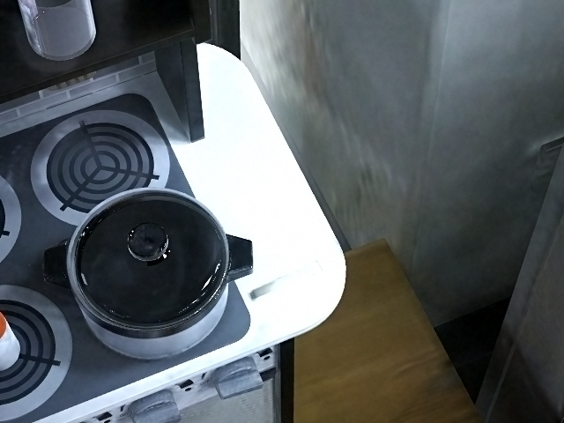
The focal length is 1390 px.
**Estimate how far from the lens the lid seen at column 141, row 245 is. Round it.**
~41 inches

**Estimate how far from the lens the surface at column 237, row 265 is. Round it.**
~42 inches

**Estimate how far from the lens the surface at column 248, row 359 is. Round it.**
~45 inches

